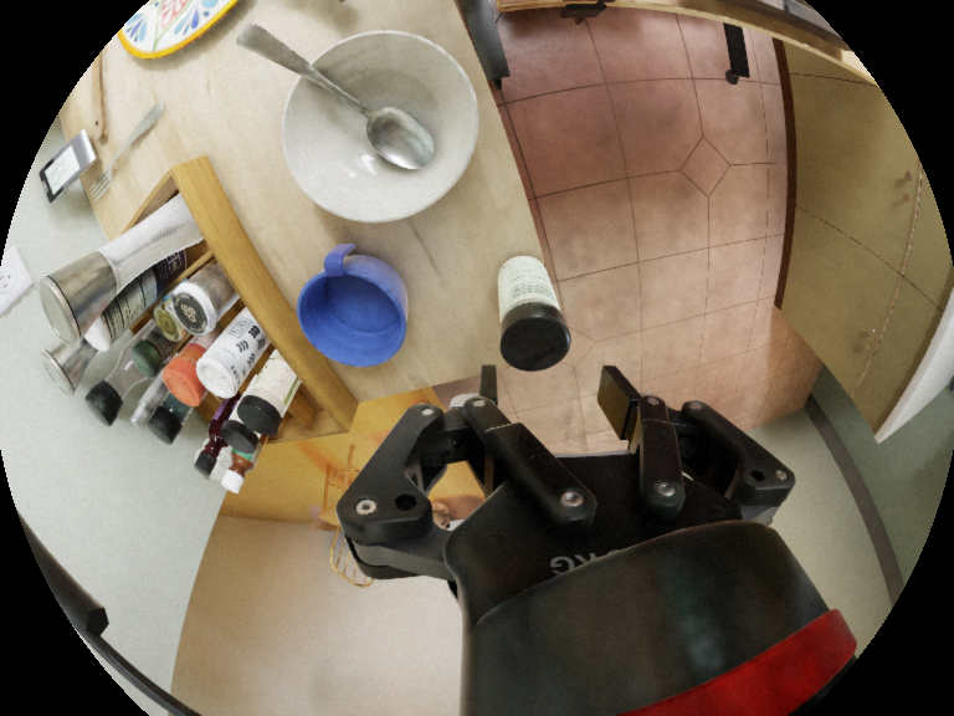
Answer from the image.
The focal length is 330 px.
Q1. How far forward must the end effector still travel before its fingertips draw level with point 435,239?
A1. It's 6.0 in.

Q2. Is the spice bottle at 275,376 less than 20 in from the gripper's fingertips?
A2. yes

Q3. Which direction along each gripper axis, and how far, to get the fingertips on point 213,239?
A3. The TCP reaches point 213,239 after a tool-frame translation of 11.1 in to the left, 3.6 in up and 3.7 in forward.

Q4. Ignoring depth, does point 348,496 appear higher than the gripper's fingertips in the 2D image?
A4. No.

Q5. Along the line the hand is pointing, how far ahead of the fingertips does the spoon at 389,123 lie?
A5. Close to 3.9 in.

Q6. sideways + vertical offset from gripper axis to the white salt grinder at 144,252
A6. The alignment correction needed for the white salt grinder at 144,252 in the gripper frame is 13.0 in to the left and 3.6 in up.

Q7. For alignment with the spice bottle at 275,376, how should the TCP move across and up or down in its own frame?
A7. The sideways and vertical offset from the gripper's axis to the spice bottle at 275,376 is 9.9 in to the left and 2.3 in down.

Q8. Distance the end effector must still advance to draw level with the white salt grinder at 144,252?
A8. About 1.6 in along the axis.

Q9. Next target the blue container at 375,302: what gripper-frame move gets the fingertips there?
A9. Looks like 5.6 in to the left, 0.1 in up and 6.7 in forward.

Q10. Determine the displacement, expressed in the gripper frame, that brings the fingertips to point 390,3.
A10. It needs 4.1 in to the left, 10.8 in up and 3.3 in forward.

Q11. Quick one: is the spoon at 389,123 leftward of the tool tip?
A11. yes

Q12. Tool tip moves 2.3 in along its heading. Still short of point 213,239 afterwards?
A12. yes

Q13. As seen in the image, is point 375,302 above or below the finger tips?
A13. Point 375,302 appears above the finger tips in the image.

